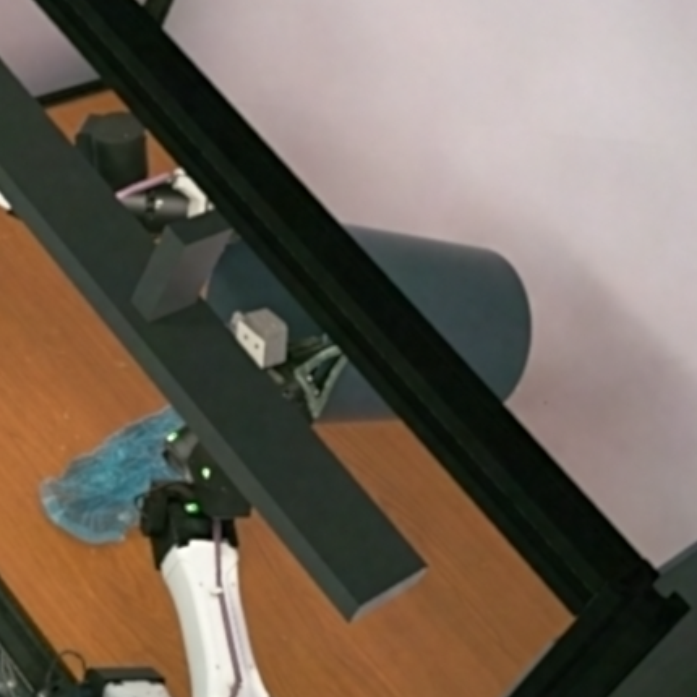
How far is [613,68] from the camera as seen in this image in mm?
2219

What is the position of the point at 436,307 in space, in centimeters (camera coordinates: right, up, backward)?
(9.1, 4.3, -191.3)

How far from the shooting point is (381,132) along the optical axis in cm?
252.0

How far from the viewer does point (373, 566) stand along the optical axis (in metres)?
1.182

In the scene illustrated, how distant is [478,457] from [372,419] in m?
0.848

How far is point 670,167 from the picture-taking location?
2210mm

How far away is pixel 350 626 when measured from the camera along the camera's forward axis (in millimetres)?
2276

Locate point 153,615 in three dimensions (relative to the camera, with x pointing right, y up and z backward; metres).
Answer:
(-0.227, -0.309, -2.173)

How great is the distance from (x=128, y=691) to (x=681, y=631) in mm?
587

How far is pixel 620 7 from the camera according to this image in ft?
7.162

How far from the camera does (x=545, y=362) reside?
245.2 cm

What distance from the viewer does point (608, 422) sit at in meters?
2.410

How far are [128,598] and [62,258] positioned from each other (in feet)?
3.215

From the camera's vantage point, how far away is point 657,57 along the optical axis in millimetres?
2170

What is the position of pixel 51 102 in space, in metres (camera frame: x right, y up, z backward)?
(-0.439, 0.362, -2.719)
